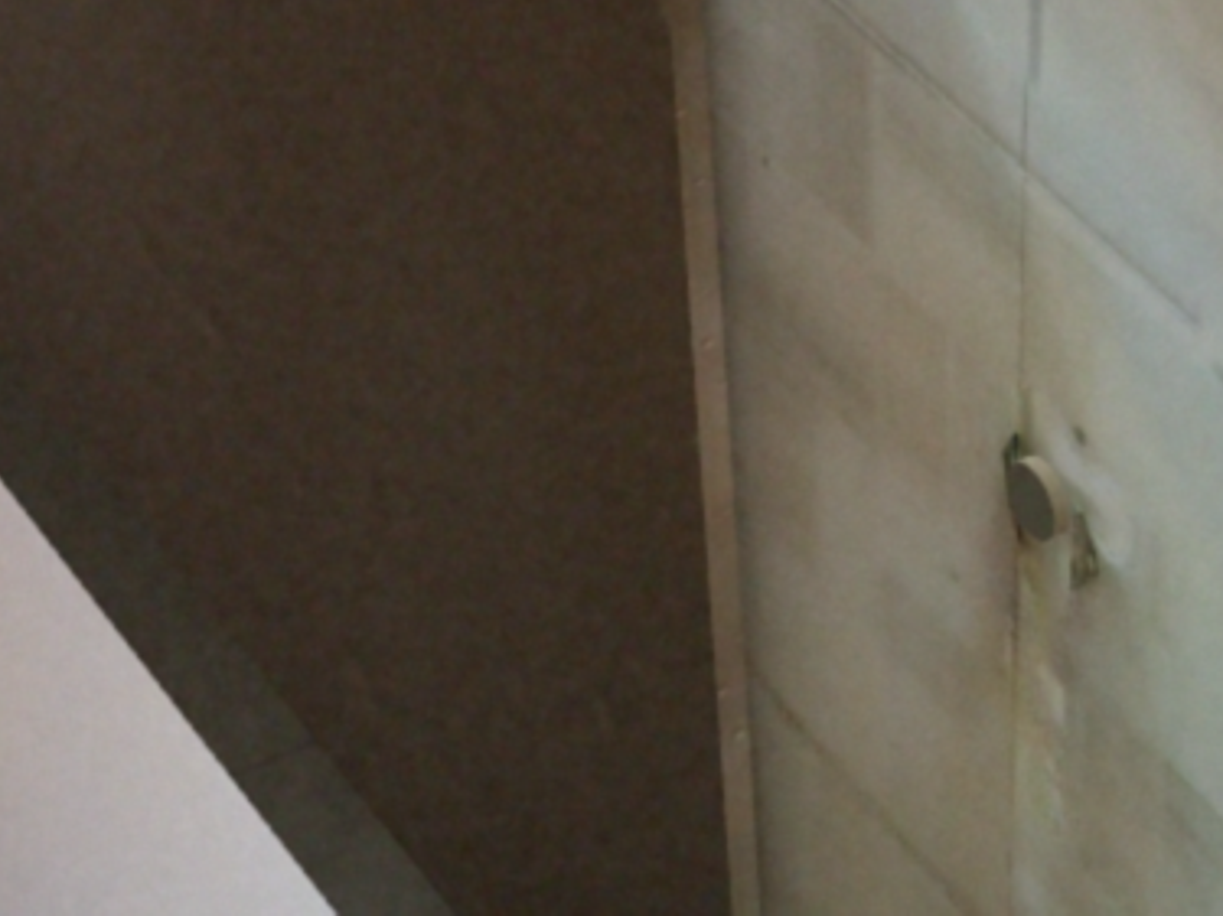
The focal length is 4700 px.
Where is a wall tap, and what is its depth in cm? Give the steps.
Position in the image: (1035, 477)
Opposite edges: (1018, 459), (1057, 537)
Span in the image = √((1057 − 1018)² + (537 − 459)²) = 87 px
Real span ≈ 2.4 cm
Depth = focal length × real span ÷ span in the image = 4700 × 2.4 ÷ 87 = 129.7 cm
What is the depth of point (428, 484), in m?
1.738
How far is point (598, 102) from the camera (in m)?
1.487
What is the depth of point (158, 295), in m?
1.947
